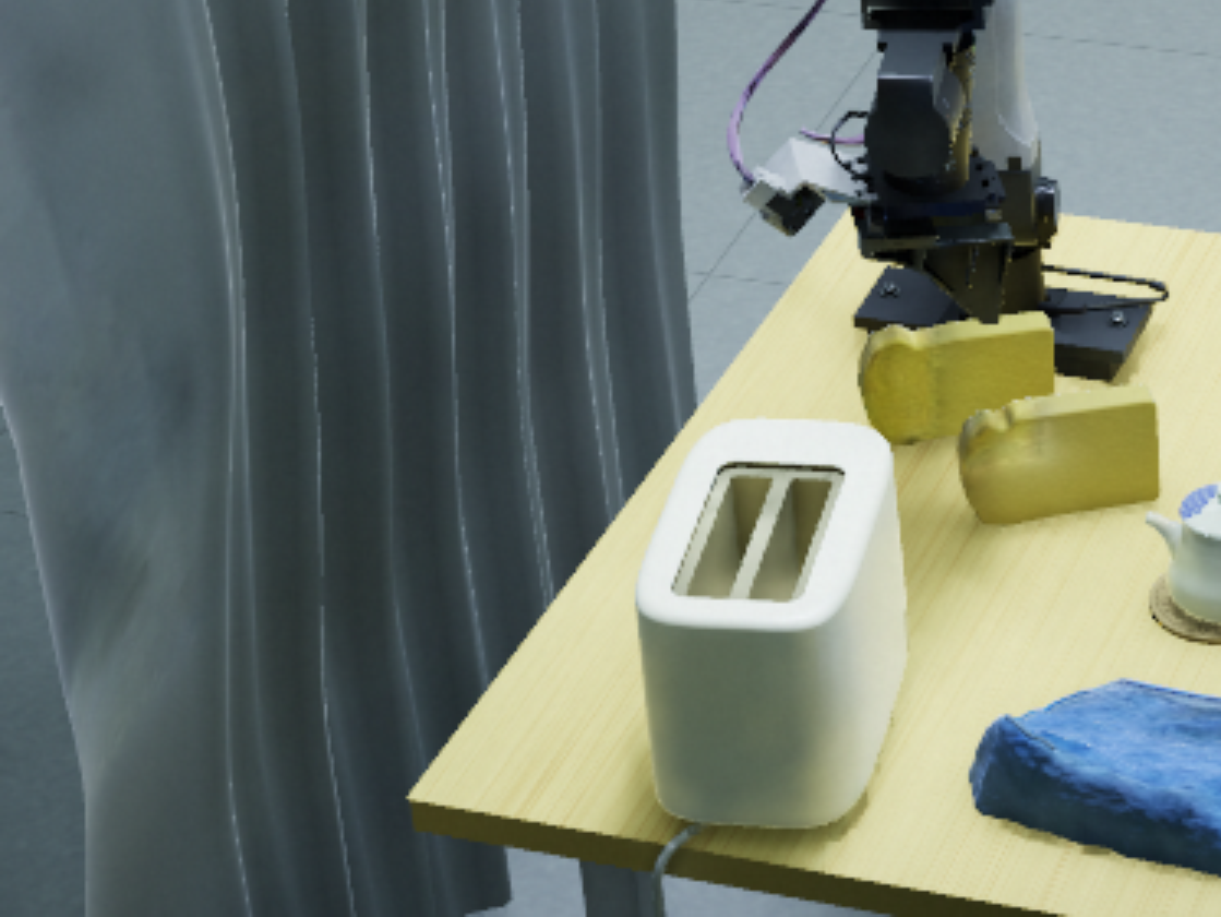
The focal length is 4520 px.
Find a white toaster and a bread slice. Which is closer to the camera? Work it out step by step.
White toaster: pixel (810, 650), depth ~ 275.1 cm
Bread slice: pixel (1013, 456), depth ~ 308.5 cm
Depths: 275.1 < 308.5
Closer to the camera: white toaster
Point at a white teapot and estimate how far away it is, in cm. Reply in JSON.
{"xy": [1209, 571], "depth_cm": 296.8}
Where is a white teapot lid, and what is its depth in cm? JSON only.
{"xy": [1206, 512], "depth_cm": 297.4}
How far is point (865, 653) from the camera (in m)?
2.821
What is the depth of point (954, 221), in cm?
303.0
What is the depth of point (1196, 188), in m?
4.995
